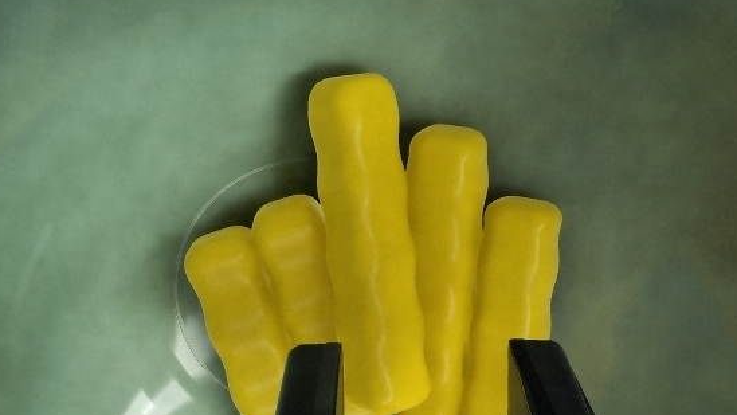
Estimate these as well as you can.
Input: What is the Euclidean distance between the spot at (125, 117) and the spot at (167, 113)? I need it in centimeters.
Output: approx 0.7 cm
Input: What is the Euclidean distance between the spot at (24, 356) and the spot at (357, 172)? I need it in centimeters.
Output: approx 6.4 cm
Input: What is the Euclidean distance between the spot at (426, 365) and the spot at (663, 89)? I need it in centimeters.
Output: approx 5.9 cm
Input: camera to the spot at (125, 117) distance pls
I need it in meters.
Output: Looks like 0.175 m.
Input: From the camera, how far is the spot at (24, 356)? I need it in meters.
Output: It's roughly 0.182 m from the lens.
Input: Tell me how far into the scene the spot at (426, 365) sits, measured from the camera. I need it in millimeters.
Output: Looks like 181 mm.
